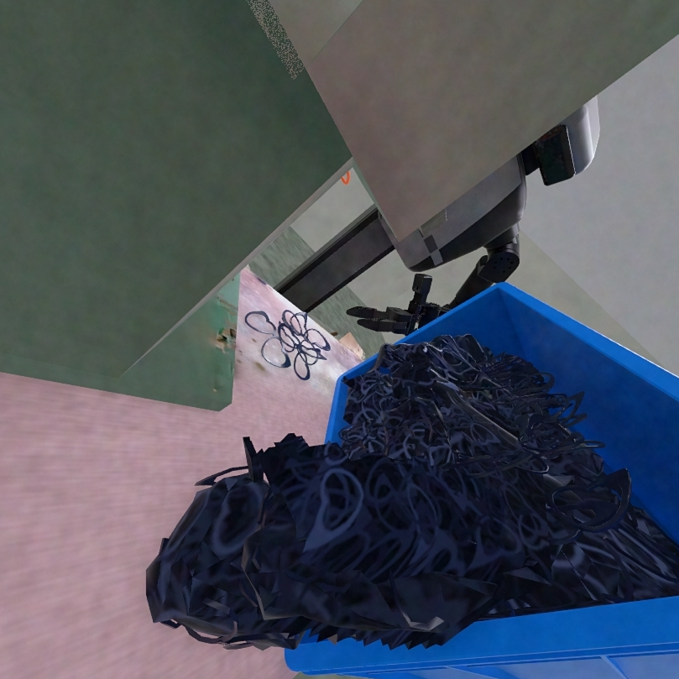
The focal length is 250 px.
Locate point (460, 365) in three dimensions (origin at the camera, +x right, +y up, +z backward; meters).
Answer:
(0.262, -0.069, -0.504)

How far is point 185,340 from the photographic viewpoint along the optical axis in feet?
1.15

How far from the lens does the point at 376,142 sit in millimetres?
162

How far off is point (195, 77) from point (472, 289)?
0.94 meters

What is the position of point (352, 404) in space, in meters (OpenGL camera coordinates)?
(0.040, -0.165, -0.563)

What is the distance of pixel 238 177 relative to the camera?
0.16 metres

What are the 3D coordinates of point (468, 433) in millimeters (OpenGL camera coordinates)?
(175, -131, -300)

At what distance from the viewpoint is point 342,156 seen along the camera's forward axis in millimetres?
164

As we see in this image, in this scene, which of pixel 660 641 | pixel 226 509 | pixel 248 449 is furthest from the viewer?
pixel 248 449

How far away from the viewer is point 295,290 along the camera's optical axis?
3.435ft

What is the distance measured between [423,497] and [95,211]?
30.6 cm

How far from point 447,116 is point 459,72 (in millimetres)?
16

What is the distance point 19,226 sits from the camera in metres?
0.16

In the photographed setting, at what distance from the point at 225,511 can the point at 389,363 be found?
16.54 inches

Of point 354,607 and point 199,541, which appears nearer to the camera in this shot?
point 354,607

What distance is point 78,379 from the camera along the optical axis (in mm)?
251

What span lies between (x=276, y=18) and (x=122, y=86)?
69mm

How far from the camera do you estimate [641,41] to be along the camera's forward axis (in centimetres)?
15.2

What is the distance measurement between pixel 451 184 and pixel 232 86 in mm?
137

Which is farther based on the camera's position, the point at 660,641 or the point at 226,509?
the point at 226,509

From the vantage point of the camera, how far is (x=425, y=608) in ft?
0.50

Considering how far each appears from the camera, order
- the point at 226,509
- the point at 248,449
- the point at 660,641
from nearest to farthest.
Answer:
the point at 660,641 < the point at 226,509 < the point at 248,449

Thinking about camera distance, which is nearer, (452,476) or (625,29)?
(625,29)
